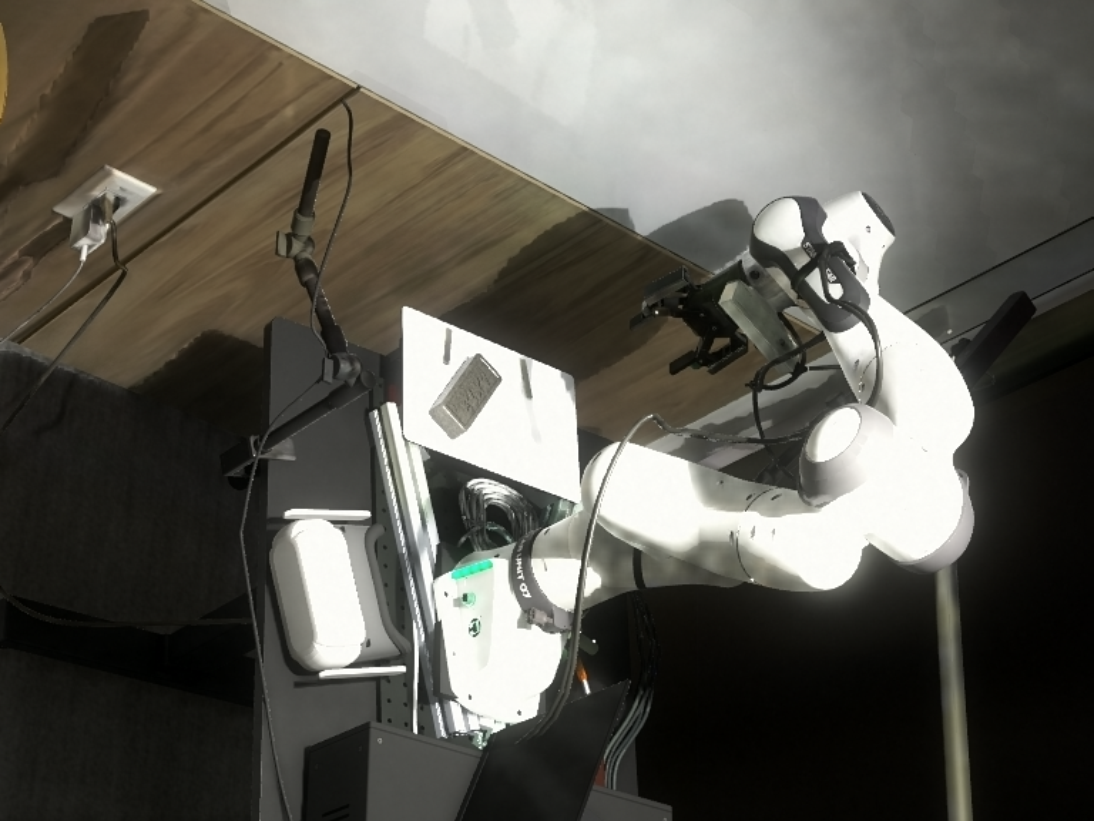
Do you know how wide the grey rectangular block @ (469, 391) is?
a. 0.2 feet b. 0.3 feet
a. 0.2 feet
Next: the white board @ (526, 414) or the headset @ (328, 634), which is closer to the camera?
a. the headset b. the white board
a. the headset
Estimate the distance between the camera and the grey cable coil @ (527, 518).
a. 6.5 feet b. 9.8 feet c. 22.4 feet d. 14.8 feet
b. 9.8 feet
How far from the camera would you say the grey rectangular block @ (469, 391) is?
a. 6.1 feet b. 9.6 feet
b. 9.6 feet
